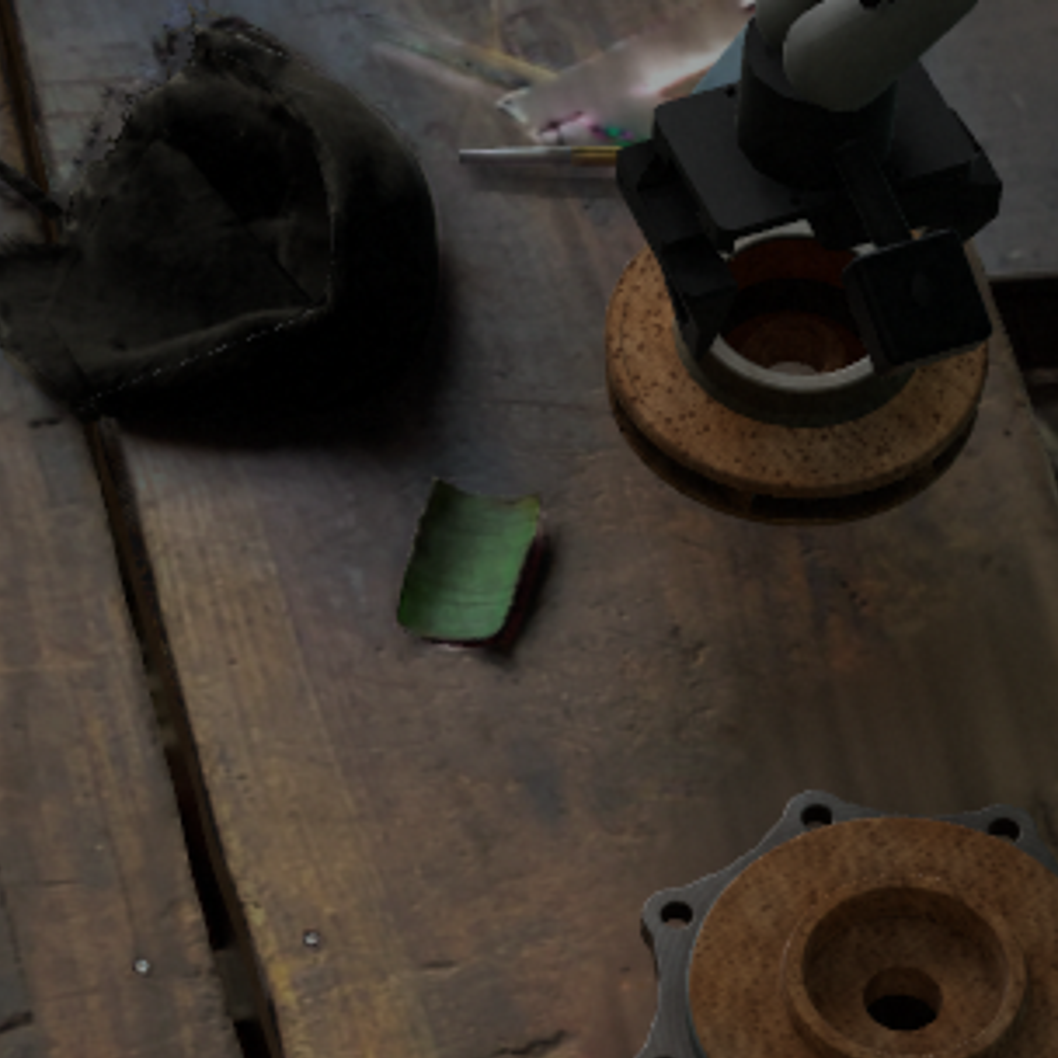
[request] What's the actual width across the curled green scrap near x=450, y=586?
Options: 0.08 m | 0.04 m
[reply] 0.04 m
